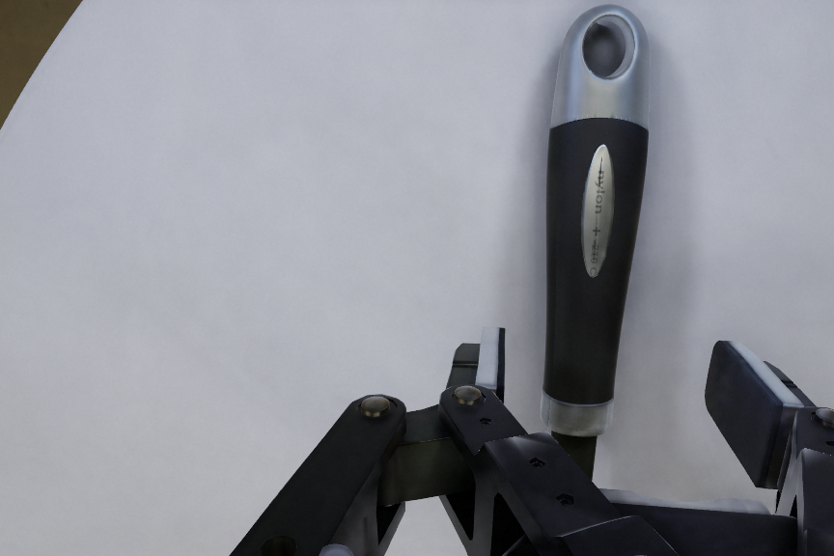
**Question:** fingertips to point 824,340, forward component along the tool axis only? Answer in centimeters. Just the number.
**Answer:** 3.8

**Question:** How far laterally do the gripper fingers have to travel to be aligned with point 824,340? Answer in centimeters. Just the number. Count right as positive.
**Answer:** 8.4

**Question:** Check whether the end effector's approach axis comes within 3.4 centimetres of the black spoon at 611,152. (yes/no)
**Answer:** no

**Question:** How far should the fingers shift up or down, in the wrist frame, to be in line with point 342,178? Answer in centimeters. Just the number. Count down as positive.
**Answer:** -4.6

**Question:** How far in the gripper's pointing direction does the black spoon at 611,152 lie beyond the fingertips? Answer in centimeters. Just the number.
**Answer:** 1.5

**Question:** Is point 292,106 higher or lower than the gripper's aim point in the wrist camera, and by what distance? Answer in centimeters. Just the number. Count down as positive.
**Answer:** -6.9

